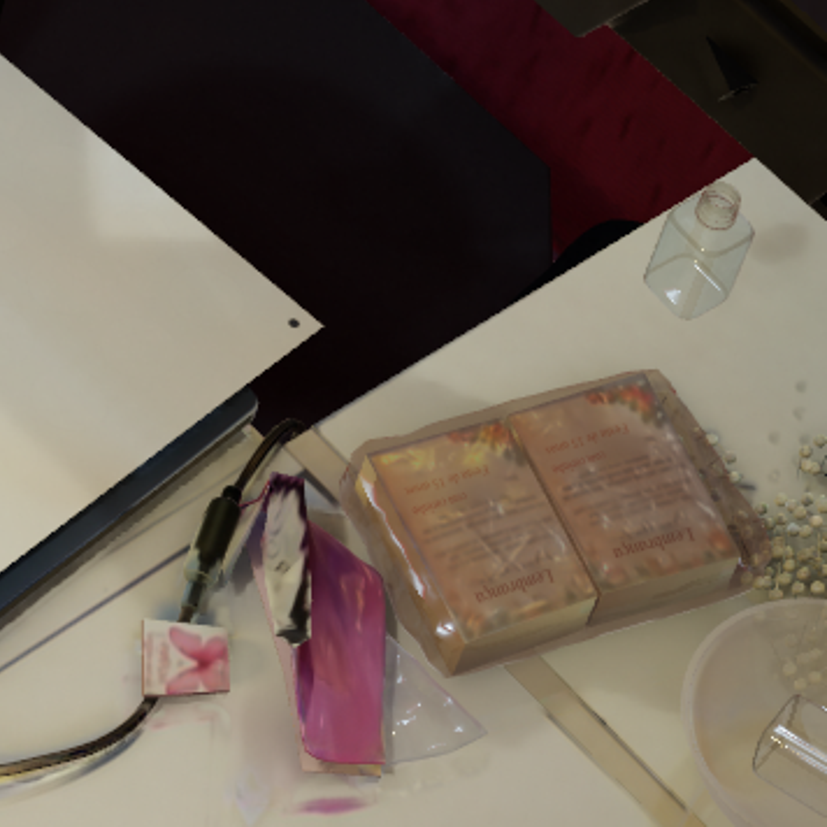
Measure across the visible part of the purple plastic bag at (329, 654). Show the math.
True size ~ 11.3 cm
Edges: (239, 522), (402, 761)
Apparent size = sqrt((402 - 239)**2 + (761 - 522)**2) = 289 px
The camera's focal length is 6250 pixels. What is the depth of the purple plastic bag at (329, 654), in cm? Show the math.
Depth = focal length * true size / apparent size = 6250 * 11.3 / 289 = 244.4 cm
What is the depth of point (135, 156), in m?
3.23
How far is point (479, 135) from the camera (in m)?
3.27
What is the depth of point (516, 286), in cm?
321.4
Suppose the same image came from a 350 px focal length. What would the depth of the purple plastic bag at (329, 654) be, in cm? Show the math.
Depth = focal length * true size / apparent size = 350 * 11.3 / 289 = 13.7 cm
